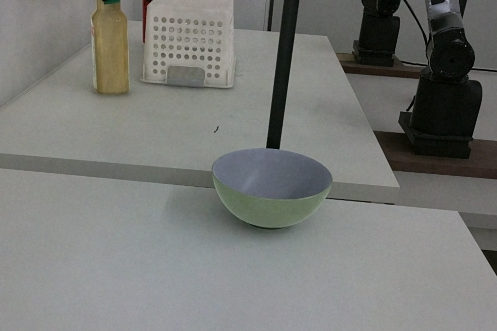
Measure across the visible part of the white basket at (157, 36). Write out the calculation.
Physical size ≈ 16.9 cm
Edge pixels: (144, 41), (233, 44)
Size in pixels = √((233 - 144)² + (44 - 41)²) = 89 px
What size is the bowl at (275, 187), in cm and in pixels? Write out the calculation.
Physical size ≈ 11.7 cm
Edge pixels: (216, 188), (330, 188)
Size in pixels = 330 - 216 = 114 px
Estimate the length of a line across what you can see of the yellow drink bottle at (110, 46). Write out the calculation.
Physical size ≈ 6.2 cm
Edge pixels: (92, 47), (128, 46)
Size in pixels = √((128 - 92)² + (47 - 46)²) = 36 px
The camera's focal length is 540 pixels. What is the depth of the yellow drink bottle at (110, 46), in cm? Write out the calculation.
Distance = focal length × physical size / size in pixels = 540 × 6.2 / 36 = 93.0 cm
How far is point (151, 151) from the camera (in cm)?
75.9
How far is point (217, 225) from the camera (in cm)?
58.6
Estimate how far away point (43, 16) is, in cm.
100.7
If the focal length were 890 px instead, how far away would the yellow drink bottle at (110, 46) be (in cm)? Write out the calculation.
Distance = focal length × physical size / size in pixels = 890 × 6.2 / 36 = 153.3 cm
